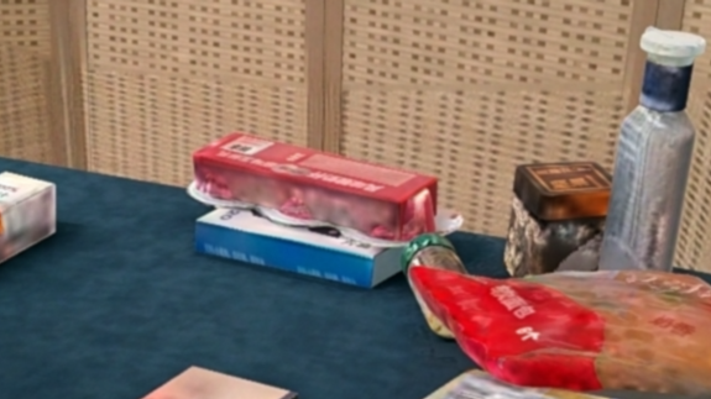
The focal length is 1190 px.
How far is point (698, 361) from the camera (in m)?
0.661
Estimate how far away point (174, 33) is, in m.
1.859
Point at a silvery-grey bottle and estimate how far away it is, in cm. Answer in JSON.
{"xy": [653, 213], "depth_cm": 79.5}
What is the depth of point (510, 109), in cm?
161.2
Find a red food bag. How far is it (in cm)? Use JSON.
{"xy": [597, 336], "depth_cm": 67.4}
